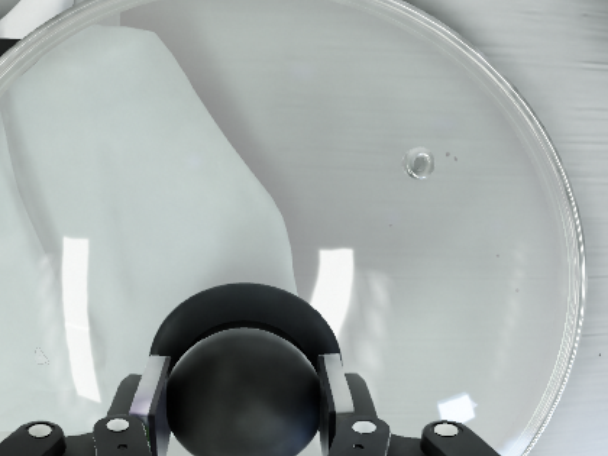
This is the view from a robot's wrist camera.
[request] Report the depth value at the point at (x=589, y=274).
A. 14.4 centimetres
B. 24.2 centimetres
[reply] B
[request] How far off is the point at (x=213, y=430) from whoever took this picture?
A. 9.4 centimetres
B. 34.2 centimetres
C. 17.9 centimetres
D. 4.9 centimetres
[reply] C
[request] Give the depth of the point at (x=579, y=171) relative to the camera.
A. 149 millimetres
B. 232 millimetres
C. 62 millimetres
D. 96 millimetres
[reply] B
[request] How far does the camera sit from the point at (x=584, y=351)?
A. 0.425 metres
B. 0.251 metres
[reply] B
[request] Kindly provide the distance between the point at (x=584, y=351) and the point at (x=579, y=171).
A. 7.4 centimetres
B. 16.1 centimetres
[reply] A
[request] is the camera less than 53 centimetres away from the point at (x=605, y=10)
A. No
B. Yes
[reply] B
